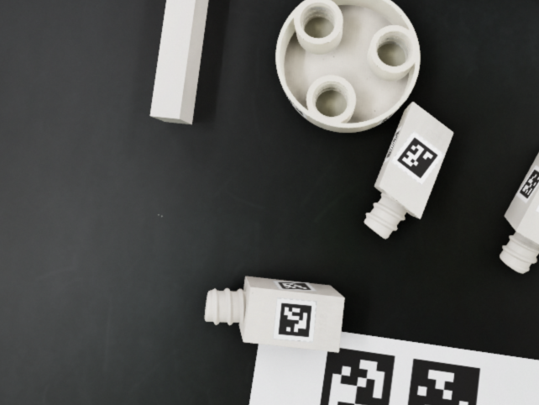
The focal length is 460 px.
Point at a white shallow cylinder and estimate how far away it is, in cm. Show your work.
Position in the image: (334, 76)
Opposite edges: (296, 109), (398, 6)
Size in pixels = √((398 − 296)² + (109 − 6)²) = 145 px
True size ≈ 10.0 cm
Distance from the camera = focal length × true size ÷ size in pixels = 460 × 10.0 ÷ 145 = 31.7 cm
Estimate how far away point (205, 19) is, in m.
0.347
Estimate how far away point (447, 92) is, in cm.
34.5
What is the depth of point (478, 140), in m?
0.342
